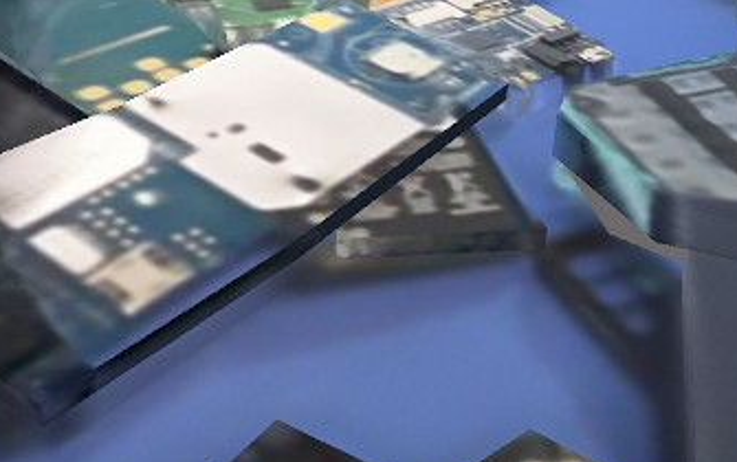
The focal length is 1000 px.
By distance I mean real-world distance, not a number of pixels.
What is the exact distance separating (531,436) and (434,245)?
0.04 meters

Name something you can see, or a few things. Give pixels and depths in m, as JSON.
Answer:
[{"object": "black phone component", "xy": [434, 223], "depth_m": 0.153}, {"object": "green circuit board", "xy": [225, 5], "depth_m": 0.216}]

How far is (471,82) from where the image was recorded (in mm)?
181

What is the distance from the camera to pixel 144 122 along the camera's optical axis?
6.40 inches

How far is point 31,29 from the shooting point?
20.7 centimetres

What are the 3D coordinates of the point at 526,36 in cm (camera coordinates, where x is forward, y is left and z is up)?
(20.5, -3.3, 4.0)

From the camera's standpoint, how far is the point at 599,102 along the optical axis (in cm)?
15.7

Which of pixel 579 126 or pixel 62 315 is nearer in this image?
pixel 62 315

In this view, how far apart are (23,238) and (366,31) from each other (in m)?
0.08

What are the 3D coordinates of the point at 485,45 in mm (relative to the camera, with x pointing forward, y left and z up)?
(201, -24, 38)

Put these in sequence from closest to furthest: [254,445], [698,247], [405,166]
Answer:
[254,445] < [698,247] < [405,166]

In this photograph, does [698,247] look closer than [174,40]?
Yes

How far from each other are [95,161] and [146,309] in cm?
3.4

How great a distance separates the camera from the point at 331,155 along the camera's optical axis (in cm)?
16.0

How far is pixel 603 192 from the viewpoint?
148 millimetres

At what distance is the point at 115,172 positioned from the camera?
0.15m

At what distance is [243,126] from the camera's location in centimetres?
16.4
